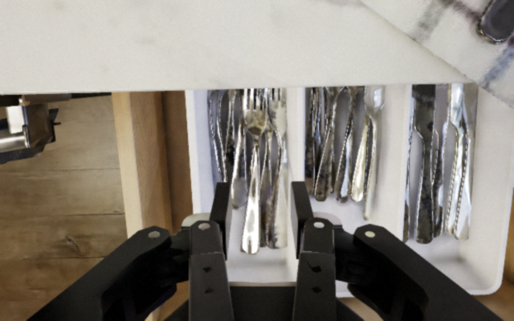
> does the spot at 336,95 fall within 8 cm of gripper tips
no
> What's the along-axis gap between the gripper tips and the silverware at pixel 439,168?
16.4 cm
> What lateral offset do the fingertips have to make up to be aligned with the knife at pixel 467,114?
right: 20.3 cm
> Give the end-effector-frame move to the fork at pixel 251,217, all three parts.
left: 0.7 cm, then down: 10.7 cm, then forward: 15.0 cm
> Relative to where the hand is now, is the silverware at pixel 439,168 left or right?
right
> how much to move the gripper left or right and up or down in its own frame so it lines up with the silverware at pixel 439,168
right: 18.2 cm, then down: 5.8 cm
